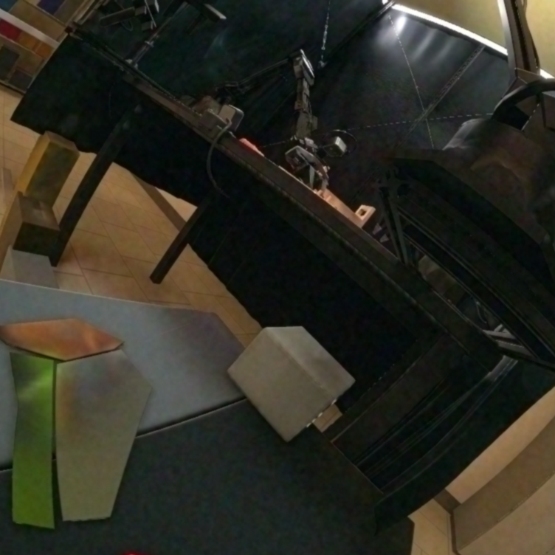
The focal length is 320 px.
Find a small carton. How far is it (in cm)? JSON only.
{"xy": [312, 382], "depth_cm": 34.7}
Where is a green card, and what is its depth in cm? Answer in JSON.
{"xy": [35, 373], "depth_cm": 18.6}
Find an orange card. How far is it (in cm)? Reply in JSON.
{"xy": [82, 337], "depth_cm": 25.7}
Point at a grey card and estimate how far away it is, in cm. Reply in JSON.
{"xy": [87, 439], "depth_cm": 18.0}
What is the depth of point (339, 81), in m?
1.313
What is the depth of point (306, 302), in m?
1.276
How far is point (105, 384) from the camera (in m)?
0.235
